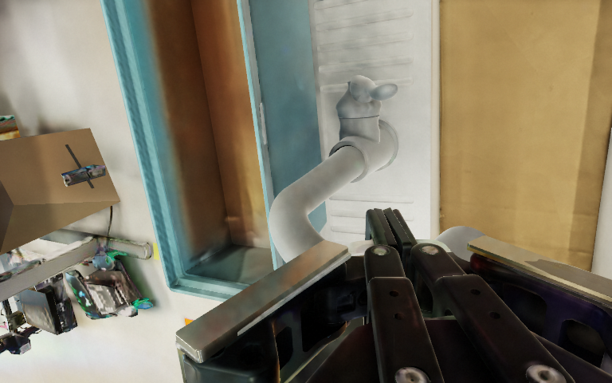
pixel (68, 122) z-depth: 56.0 inches
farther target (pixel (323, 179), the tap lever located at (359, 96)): the tap lever located at (359, 96)
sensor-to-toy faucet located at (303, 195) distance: 7.7 inches
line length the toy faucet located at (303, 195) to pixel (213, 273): 5.1 inches
